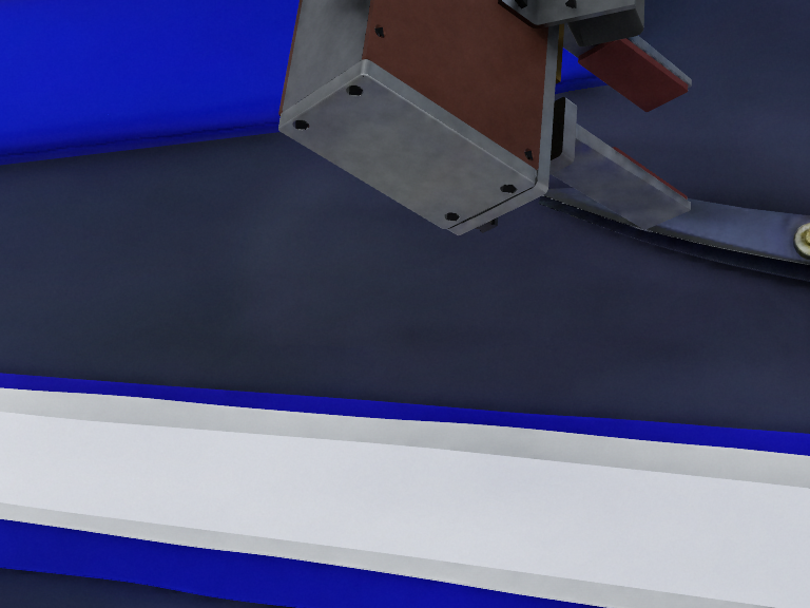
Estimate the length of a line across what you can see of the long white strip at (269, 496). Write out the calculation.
Physical size ≈ 4.6 cm
Edge pixels: (265, 537), (276, 436)
Size in the image = √((276 − 265)² + (537 − 436)²) = 102 px
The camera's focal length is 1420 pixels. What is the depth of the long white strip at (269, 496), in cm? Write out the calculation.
Distance from the camera = focal length × physical size / size in the image = 1420 × 4.6 / 102 = 64.0 cm
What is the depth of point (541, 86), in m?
0.489
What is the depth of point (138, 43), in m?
0.742
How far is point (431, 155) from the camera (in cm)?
46.4
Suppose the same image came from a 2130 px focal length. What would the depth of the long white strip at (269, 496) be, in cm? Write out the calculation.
Distance from the camera = focal length × physical size / size in the image = 2130 × 4.6 / 102 = 96.1 cm
